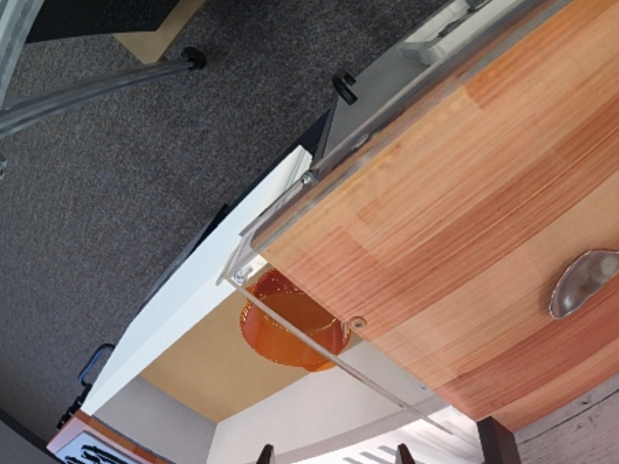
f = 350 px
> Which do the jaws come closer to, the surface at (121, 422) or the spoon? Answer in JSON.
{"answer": "spoon"}
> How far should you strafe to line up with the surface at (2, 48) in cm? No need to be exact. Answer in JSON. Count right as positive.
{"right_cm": -16}
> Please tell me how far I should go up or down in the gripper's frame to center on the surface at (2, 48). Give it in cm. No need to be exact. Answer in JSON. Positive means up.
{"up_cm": 17}
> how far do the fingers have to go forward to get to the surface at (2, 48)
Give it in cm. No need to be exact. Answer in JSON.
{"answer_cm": 2}
